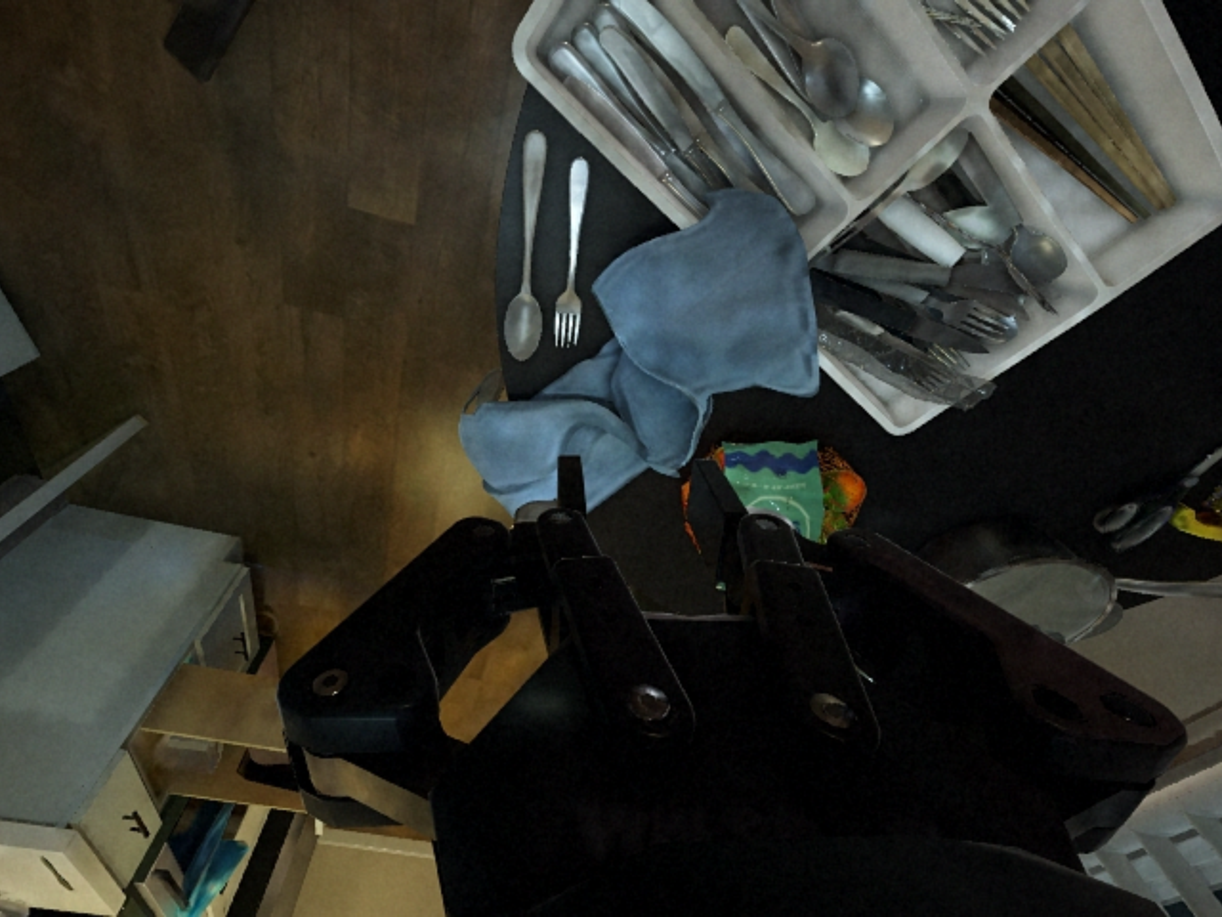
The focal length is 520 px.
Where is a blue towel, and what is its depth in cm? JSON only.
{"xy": [699, 291], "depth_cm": 43.7}
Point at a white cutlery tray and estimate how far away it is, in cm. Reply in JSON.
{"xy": [1171, 104], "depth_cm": 37.6}
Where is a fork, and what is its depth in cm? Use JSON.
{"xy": [577, 169], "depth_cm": 43.9}
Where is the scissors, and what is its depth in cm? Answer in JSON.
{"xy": [1131, 532], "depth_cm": 63.4}
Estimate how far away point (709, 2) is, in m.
0.37
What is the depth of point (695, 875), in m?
0.04
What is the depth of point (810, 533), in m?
0.58
